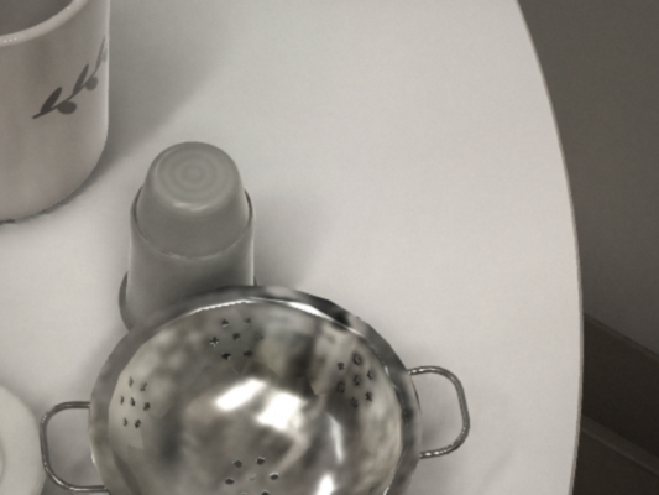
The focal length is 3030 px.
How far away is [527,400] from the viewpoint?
973 millimetres

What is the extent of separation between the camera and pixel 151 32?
3.452 ft

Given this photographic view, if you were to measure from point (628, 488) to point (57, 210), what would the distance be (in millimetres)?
857

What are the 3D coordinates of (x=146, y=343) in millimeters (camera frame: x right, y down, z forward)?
(-56, 29, 932)

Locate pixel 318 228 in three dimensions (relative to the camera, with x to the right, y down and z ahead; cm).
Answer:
(-0.4, -0.6, 100.8)

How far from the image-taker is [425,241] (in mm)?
1007

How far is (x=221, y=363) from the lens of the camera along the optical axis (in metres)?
0.95

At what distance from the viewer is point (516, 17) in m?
1.06

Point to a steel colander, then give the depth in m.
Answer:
(192,376), 0.949 m

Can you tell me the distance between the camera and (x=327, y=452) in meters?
0.94

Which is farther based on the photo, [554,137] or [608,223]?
[608,223]

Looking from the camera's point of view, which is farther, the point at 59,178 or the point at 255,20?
the point at 255,20

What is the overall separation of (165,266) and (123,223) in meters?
0.07

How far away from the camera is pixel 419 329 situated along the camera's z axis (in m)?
0.99

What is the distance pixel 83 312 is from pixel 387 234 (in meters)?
0.10

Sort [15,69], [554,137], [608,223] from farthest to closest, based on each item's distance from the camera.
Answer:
[608,223] → [554,137] → [15,69]

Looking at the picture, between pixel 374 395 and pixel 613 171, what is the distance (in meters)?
0.73

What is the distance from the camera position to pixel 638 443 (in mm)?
1813
